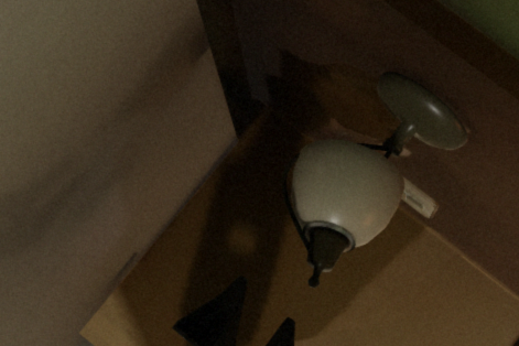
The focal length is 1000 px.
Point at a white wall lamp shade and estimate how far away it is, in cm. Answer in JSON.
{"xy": [343, 203], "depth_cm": 94.0}
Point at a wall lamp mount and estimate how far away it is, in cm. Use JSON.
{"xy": [436, 122], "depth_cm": 95.5}
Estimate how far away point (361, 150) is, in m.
0.952
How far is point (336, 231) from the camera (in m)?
0.947
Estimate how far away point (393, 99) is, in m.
0.972
